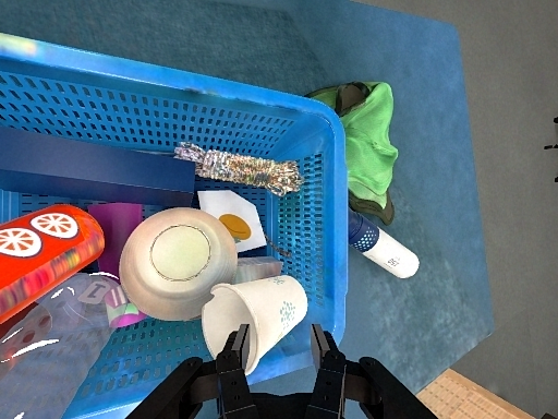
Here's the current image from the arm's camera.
* **depth offset the blue basket at pixel column 312, row 128 relative to the dark blue box at pixel column 121, row 177:** 5 cm.
* **depth offset the white bottle at pixel column 400, row 259 relative to the point at column 138, row 8:** 10 cm.
* **depth offset the point at column 417, row 222 relative to the point at column 271, row 211:** 13 cm.
